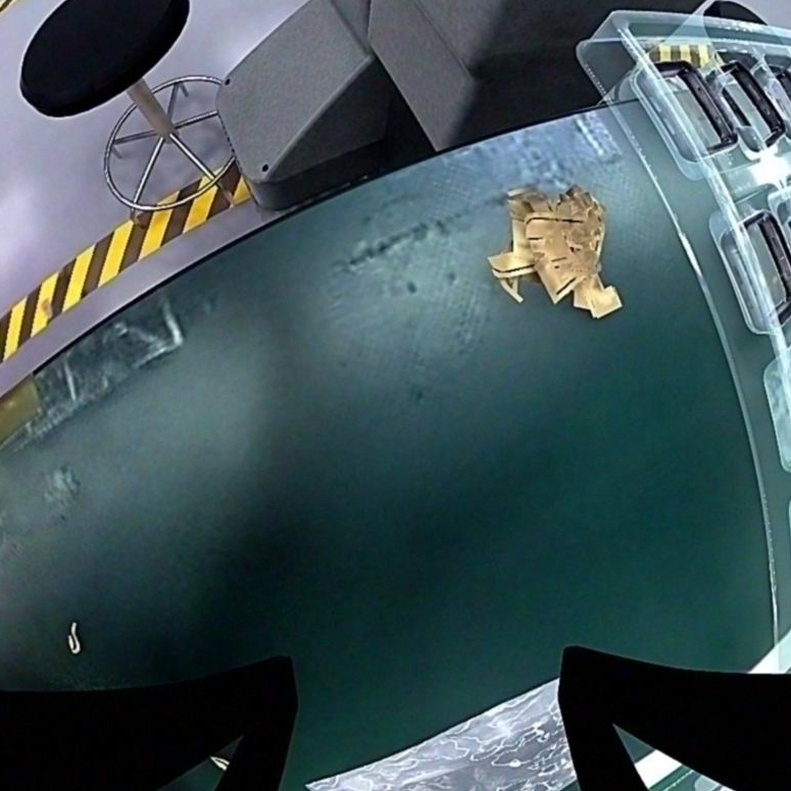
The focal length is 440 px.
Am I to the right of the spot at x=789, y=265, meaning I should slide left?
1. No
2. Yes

1.

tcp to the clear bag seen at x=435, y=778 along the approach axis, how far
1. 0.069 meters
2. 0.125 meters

1.

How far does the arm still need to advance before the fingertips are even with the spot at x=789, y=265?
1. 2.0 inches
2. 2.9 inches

2.

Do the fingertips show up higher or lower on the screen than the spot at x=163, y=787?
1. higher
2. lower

1.

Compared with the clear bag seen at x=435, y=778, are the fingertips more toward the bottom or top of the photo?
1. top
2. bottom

1.

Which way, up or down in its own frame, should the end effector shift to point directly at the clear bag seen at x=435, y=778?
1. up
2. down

2.

